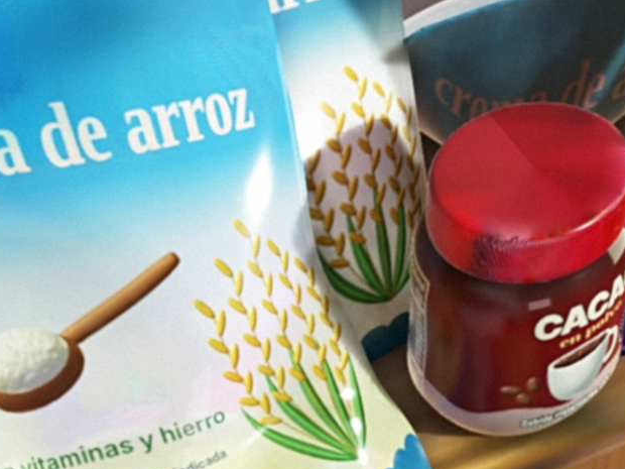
[request] How far into the scene is point 98,65, counting from the camera? (Unit: meters) Roughly is fine.
[reply] The distance between the camera and point 98,65 comes out to 0.49 metres.
[request] Can you tell how far the light blue bag located at 112,381 is from the camera? (Unit: meters) Roughly is fine.
[reply] The scene depth at the light blue bag located at 112,381 is 0.49 metres.
[request] is point 189,193 closer than 0.3 metres to the camera
[reply] no
